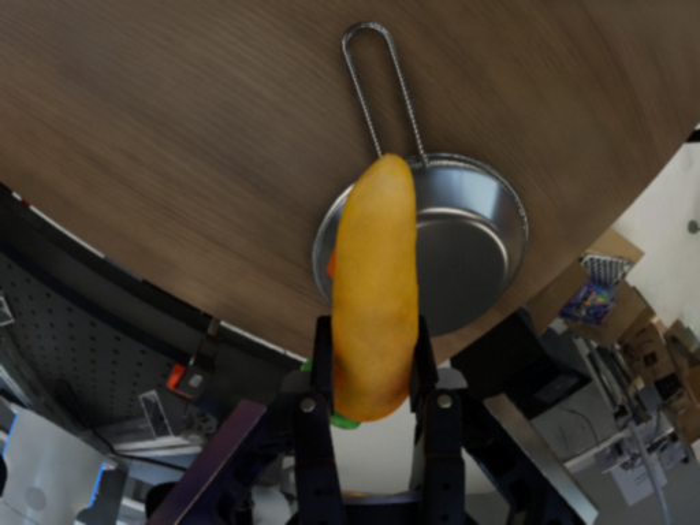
> Camera distance of the yellow-orange carrot at (384, 201)? Round it.
roughly 3 inches
> Camera distance of point (291, 75)? Round it.
roughly 5 inches
> Camera distance of point (365, 387)? Round it.
roughly 4 inches
> Camera distance of the silver metal pan at (484, 245)? Round it.
roughly 6 inches
